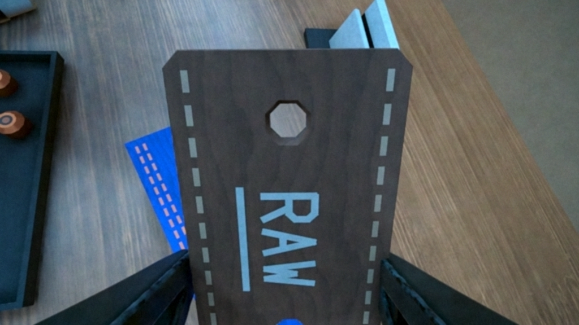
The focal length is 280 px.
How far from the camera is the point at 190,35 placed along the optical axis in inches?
11.87

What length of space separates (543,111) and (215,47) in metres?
0.369

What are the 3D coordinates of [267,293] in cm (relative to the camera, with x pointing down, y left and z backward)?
(4.0, 0.7, -8.5)

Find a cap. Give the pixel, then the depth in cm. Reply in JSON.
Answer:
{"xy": [8, 122], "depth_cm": 22.1}

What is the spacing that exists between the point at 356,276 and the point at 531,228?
32.5 cm

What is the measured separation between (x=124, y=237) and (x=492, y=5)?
464 millimetres

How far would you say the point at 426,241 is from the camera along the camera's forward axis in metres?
0.274

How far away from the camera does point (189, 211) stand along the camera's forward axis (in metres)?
0.076

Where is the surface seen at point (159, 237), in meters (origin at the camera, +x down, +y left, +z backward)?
(0.061, 0.106, -0.231)

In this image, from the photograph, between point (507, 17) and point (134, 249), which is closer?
point (134, 249)

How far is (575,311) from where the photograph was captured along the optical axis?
0.279 meters

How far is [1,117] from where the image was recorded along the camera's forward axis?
221 mm

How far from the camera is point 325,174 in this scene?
7.3cm

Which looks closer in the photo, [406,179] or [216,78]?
[216,78]

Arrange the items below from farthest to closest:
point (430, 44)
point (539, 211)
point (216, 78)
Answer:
point (430, 44)
point (539, 211)
point (216, 78)

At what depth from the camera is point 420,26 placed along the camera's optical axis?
0.373 m

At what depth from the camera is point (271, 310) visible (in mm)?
87

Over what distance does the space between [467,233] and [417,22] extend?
0.275 meters
